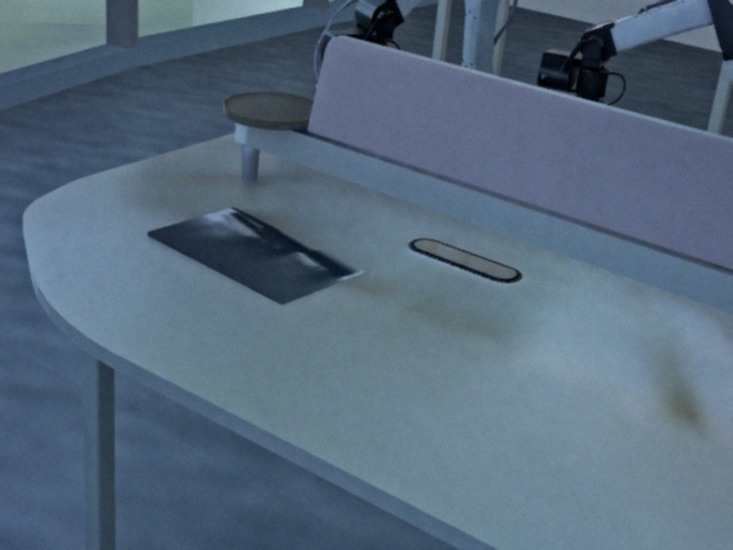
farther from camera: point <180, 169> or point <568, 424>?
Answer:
Point <180, 169> is further.
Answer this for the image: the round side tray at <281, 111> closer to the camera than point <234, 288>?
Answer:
No
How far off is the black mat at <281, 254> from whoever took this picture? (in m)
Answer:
Maybe 1.83m.
